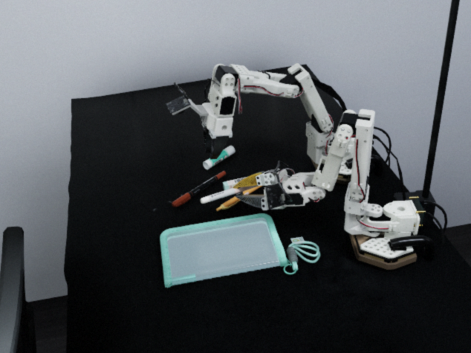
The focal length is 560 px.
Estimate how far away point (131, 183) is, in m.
1.182
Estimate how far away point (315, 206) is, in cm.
109.8
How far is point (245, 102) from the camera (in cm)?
145.9
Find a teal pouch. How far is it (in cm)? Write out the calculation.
Location: (258, 244)
Endpoints: (161, 255), (305, 240)
Span in the image = √((305 - 161)² + (255 - 240)²) = 145 px
Actual span ≈ 25.5 cm
Distance = focal length · actual span / span in the image = 560 · 25.5 / 145 = 98.5 cm
